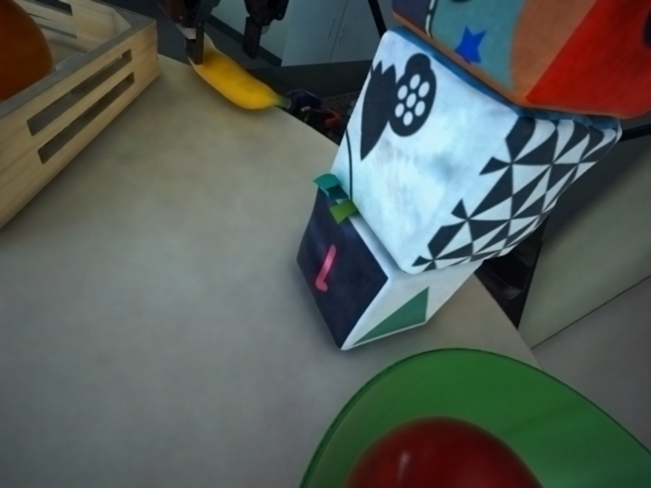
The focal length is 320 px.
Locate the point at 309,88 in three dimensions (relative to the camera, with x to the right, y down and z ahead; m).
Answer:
(-0.032, -0.313, 0.652)

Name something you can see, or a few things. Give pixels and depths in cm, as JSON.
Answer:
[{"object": "fabric cube", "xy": [433, 119], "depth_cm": 11.9}, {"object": "yellow banana", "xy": [213, 71], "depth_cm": 35.5}]

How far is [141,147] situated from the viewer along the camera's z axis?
27.6cm

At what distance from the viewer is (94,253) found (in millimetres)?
198

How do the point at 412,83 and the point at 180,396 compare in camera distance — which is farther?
the point at 180,396

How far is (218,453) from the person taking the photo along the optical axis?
15.0 cm

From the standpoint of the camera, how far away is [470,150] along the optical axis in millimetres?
111

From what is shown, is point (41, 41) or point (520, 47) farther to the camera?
point (41, 41)

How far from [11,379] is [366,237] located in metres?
0.174

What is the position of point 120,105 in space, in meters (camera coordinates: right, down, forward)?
(-0.188, -0.127, 0.297)

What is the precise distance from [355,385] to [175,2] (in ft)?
1.109

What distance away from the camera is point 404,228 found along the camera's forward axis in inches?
5.59

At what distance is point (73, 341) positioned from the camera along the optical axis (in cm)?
16.3

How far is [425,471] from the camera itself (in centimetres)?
10.0

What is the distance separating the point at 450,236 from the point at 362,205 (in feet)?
0.163

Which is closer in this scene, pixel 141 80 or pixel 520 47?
pixel 520 47

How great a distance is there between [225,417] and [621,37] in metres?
0.202

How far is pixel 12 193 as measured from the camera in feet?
0.631
